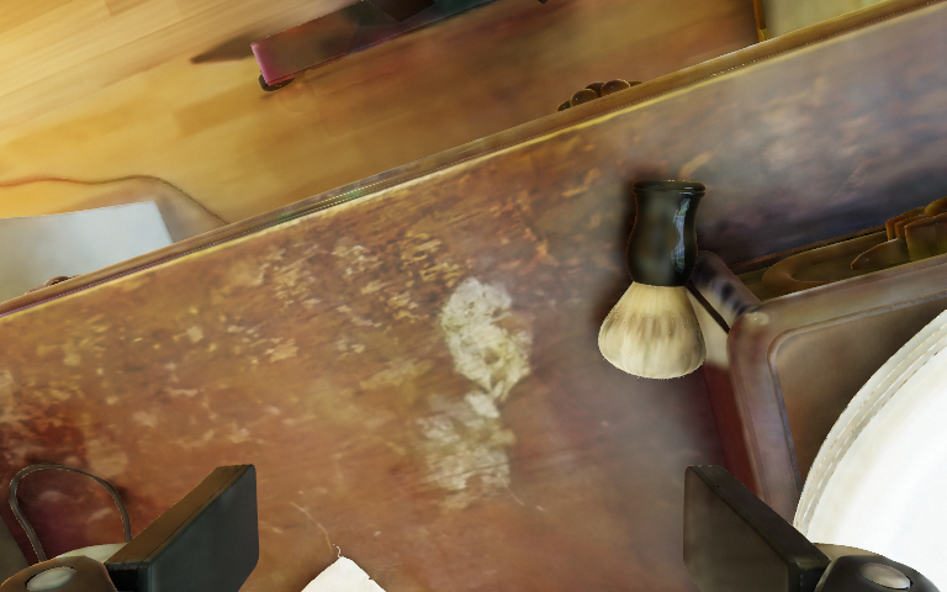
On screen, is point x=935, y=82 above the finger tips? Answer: Yes.
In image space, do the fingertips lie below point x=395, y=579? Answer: No.
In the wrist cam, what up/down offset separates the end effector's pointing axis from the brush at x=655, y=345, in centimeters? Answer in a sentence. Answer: You need 0.6 cm up.
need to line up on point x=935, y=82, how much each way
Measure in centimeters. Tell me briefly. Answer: Roughly 23.3 cm to the right and 13.9 cm up.
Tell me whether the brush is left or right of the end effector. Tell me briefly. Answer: Right, no doubt.
